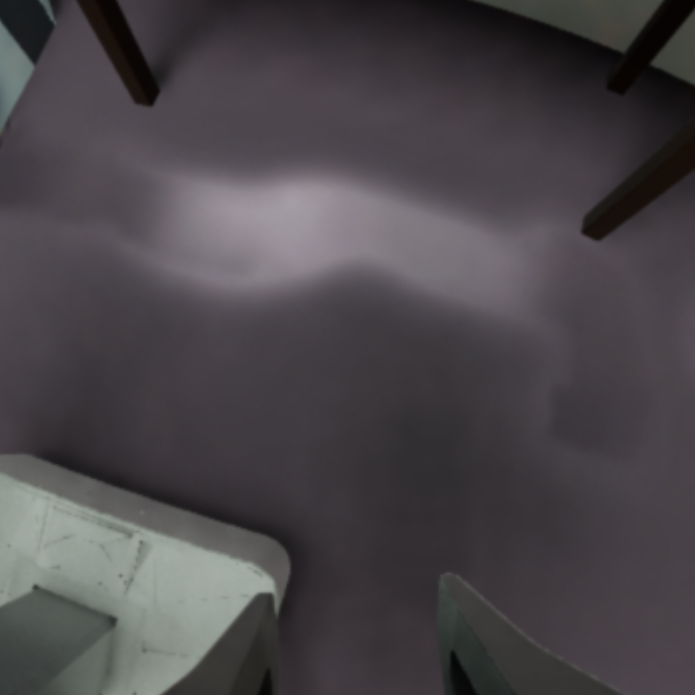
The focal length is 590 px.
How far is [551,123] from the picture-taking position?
3.337ft

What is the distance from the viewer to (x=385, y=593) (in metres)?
0.885

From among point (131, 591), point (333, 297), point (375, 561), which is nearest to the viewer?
point (131, 591)

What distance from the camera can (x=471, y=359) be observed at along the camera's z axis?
94.5cm

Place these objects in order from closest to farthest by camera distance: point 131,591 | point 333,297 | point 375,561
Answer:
point 131,591
point 375,561
point 333,297

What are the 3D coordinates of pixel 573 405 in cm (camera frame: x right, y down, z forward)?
(37.9, 9.3, 93.9)

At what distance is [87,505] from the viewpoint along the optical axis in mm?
659

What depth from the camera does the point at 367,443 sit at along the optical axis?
3.020ft

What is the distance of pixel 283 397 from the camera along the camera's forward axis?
92.8 cm

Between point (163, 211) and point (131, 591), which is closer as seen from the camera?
point (131, 591)

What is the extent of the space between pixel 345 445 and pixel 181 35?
84.5 centimetres

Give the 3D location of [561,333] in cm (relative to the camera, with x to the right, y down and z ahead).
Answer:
(36.2, -2.7, 95.6)

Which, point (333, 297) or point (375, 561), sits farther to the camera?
point (333, 297)

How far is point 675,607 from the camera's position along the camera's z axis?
0.889 m

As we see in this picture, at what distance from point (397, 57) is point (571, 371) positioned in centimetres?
65.6

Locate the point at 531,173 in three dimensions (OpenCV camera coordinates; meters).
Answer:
(0.330, -0.315, 0.999)

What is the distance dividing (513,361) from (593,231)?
27.4 centimetres

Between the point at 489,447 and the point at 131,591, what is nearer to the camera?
the point at 131,591

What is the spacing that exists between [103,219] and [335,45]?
53.8cm

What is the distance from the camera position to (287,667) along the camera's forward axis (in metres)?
0.861

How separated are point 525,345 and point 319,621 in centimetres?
56.3

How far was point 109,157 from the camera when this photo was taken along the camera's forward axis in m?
0.984

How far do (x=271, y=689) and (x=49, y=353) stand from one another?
3.197 ft
